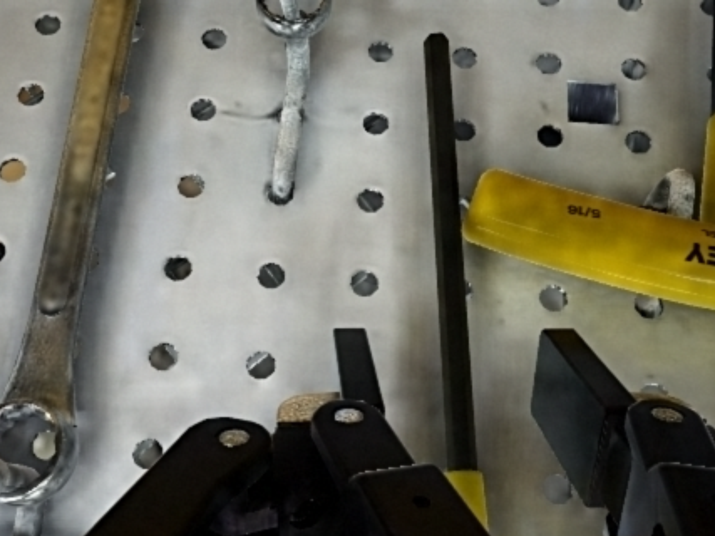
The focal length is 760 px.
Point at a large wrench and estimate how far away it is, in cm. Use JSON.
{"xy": [54, 344], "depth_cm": 18.4}
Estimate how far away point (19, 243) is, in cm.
20.6
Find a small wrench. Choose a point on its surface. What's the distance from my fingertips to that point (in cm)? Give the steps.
Where the fingertips would meet: at (449, 365), depth ≈ 17.0 cm
Small wrench: at (295, 27), depth ≈ 20.0 cm
Ahead = object depth - fingertip depth = 20.0 - 17.0 = 3.0 cm
Right of the fingertips ≈ -3.5 cm
Down from the fingertips ≈ -8.8 cm
Distance = sqrt(ahead^2 + right^2 + down^2) = sqrt(3.0^2 + (-3.5)^2 + (-8.8)^2) = 9.9 cm
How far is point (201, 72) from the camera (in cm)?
22.6
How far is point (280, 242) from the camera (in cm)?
20.8
